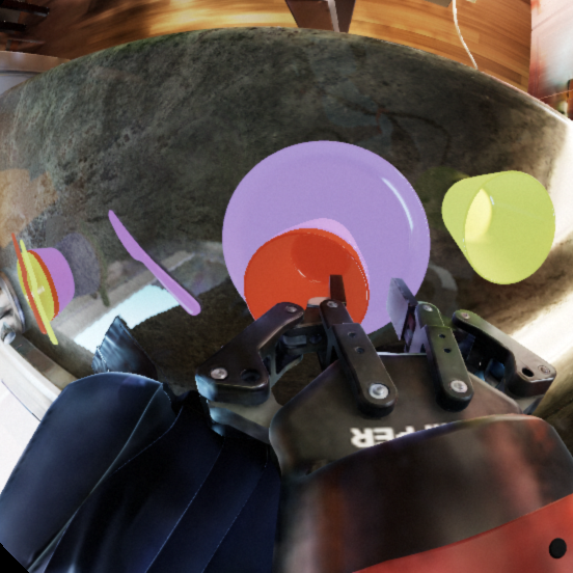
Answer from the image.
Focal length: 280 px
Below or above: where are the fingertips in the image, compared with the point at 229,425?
Above.
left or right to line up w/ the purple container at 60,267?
Left.
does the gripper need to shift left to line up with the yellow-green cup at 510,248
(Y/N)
N.
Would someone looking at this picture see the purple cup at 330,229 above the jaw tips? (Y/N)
Y.
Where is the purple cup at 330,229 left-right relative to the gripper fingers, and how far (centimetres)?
2.1 cm to the left.
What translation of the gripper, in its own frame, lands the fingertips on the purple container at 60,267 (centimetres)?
41.5 cm to the left, 3.3 cm down and 12.6 cm forward.
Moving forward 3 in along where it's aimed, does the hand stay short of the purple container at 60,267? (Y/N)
Y.
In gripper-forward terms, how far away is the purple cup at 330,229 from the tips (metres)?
0.009 m.
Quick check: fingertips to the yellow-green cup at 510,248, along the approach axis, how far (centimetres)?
2.9 cm.
